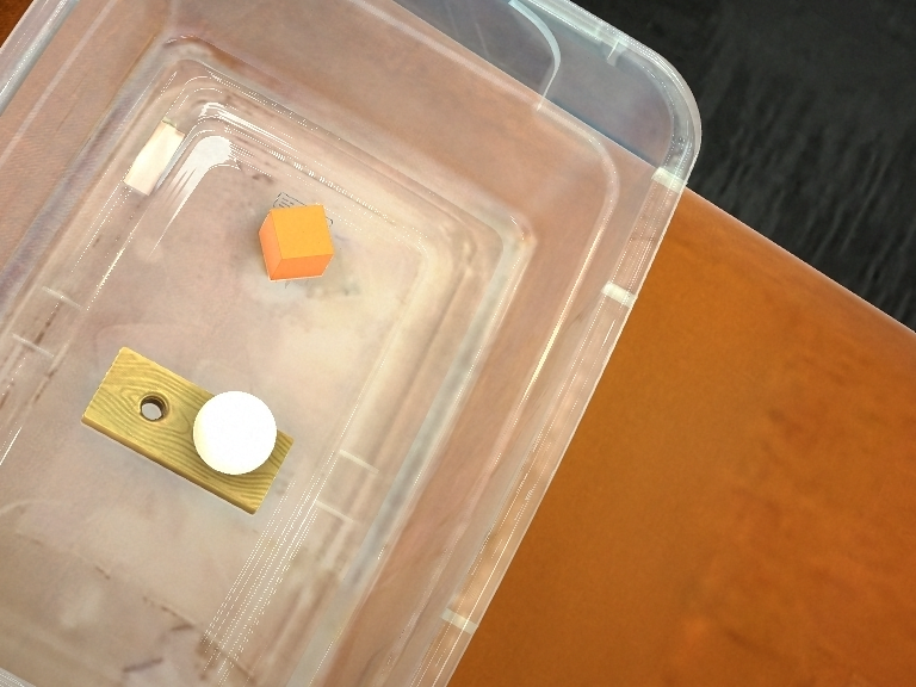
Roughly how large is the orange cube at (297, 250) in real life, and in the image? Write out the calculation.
Physical span ≈ 3.4 cm
Opposite edges: (293, 207), (300, 277)
Span in pixels = sqrt((300 - 293)^2 + (277 - 207)^2) = 70 px
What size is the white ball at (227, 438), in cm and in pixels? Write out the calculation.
Physical span ≈ 3.5 cm
Opposite edges: (205, 462), (263, 403)
Span in pixels = sqrt((263 - 205)^2 + (462 - 403)^2) = 83 px
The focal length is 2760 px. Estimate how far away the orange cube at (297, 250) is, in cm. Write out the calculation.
Distance = focal length * physical span / span in pixels = 2760 * 3.4 / 70 = 134.1 cm
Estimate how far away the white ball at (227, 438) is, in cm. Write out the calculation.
Distance = focal length * physical span / span in pixels = 2760 * 3.5 / 83 = 116.4 cm
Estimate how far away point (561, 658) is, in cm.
123.7
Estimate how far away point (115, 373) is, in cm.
121.4
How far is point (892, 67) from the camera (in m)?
2.021
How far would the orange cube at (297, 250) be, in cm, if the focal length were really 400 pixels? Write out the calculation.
Distance = focal length * physical span / span in pixels = 400 * 3.4 / 70 = 19.4 cm
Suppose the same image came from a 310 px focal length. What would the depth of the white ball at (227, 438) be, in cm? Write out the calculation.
Distance = focal length * physical span / span in pixels = 310 * 3.5 / 83 = 13.1 cm
